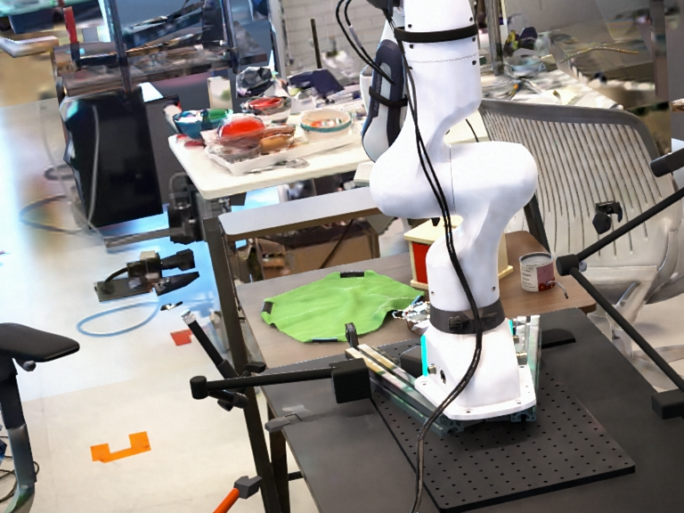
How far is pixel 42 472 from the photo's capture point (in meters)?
4.367

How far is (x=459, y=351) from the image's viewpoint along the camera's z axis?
2643mm

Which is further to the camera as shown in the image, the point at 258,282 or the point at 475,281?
the point at 258,282

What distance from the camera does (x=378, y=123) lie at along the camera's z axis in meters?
2.891

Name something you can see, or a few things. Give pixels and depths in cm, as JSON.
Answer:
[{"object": "green cloth", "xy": [309, 307], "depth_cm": 335.1}]

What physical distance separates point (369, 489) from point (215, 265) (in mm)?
1027

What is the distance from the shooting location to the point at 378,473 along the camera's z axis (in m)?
2.624

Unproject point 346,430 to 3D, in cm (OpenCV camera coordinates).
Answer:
(0.6, 28.2, 277.7)

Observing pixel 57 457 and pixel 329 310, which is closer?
pixel 329 310

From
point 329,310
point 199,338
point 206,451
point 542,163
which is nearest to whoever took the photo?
point 199,338

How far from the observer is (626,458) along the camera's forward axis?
254.6 cm

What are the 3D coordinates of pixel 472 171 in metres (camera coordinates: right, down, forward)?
(0.196, -0.128, 2.584)

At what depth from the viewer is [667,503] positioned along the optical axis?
95.68 inches

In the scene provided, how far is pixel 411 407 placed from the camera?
108.85 inches

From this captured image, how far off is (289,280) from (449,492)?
106.9cm

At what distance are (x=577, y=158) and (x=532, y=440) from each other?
1.269 m

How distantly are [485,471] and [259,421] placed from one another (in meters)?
0.945

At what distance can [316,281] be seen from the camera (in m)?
3.472
